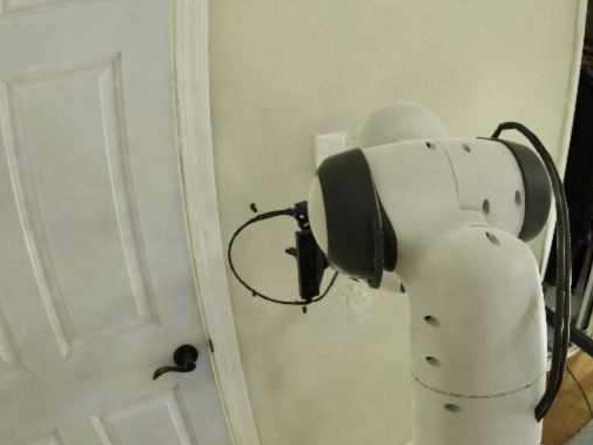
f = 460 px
Q: how far between the white door near (58, 132) and the spot at (291, 210)
Report lengths in centimeters. Use a full sentence.
A: The segment joining the white door near (58, 132) and the spot at (291, 210) has a length of 50.4 cm.
Q: Between the spot at (38, 20) and the spot at (415, 352), what's the distance, in centimeters? Use a full sentence.
A: The spot at (38, 20) and the spot at (415, 352) sit about 88.3 cm from each other.
Q: For this image, determine the depth of the spot at (291, 210). Report lengths in centimeters. Use a full sentence.
A: The spot at (291, 210) has a depth from the camera of 77.6 cm.
Q: Quick one: depth of the spot at (285, 12), in centimeters? Use a full sentence.
A: Along the camera's viewing axis, the spot at (285, 12) is 96.4 cm out.
Q: What's the z-distance of the white door near (58, 132) from the camera, in centimeters? Use a full sentence.
A: From the viewpoint of this photo, the white door near (58, 132) is 83.5 cm away.
Q: Please compute the straight-line distance between the spot at (285, 168) and the spot at (567, 258). Report lengths in centimeters. Use a full sentence.
A: The 3D distance between the spot at (285, 168) and the spot at (567, 258) comes to 84.4 cm.
Q: What's the as-the-crow-flies distance from the spot at (285, 12) to the spot at (316, 197), in centimeters? Use a full sentence.
A: Taking depth into account, the spot at (285, 12) and the spot at (316, 197) are 74.9 cm apart.
Q: Determine whether the spot at (415, 352) or the spot at (316, 197) is closer to the camera. Use a full sentence.
A: Of the spot at (415, 352) and the spot at (316, 197), nearest the camera position is the spot at (415, 352).
